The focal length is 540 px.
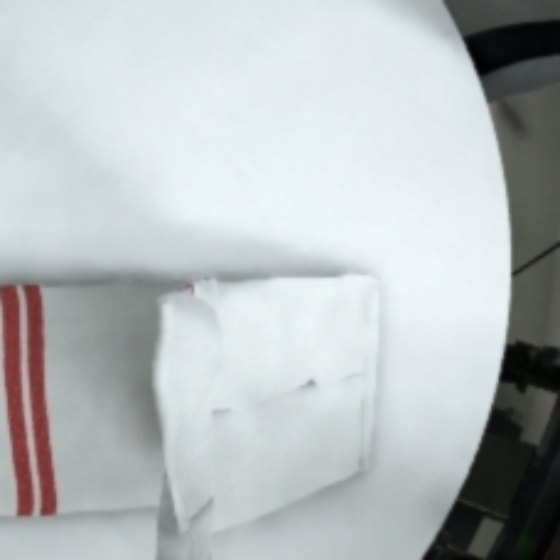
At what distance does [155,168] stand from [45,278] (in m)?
0.096

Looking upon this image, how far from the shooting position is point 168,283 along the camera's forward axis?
32.1 cm

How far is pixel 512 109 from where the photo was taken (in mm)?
1640

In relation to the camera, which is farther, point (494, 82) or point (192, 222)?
point (494, 82)

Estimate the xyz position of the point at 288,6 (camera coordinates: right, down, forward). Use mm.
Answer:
(13, -203, 370)

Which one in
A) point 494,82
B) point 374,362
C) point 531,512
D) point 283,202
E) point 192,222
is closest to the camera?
point 192,222

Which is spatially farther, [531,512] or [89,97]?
[531,512]

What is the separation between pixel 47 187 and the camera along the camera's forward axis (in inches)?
11.39

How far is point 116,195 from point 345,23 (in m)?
0.231

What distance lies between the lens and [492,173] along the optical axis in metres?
0.471

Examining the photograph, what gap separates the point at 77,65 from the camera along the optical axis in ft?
0.972

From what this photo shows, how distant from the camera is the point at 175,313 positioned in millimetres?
113

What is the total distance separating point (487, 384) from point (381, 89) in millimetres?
271

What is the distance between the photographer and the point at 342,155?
38.8 centimetres

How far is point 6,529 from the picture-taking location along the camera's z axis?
27.6cm

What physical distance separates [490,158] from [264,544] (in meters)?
0.375

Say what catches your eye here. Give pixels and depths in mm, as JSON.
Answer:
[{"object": "white towel", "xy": [148, 431], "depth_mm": 313}]

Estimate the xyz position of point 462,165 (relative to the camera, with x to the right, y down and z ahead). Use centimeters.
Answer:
(16.3, -9.5, 45.1)
